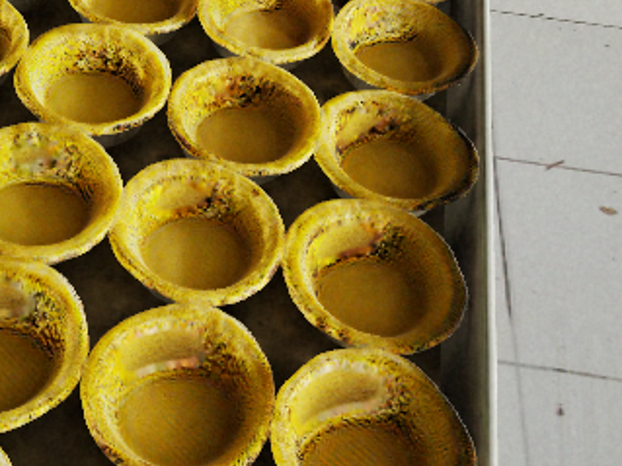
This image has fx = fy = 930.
camera range to pixel [137, 443] = 297 millimeters
camera range to pixel [213, 353] = 314 millimeters
camera range to pixel [377, 137] = 402 millimeters
camera range to pixel [334, 357] = 313 millimeters
camera range to pixel [166, 373] = 314 millimeters
camera range to pixel [465, 155] = 385 millimeters
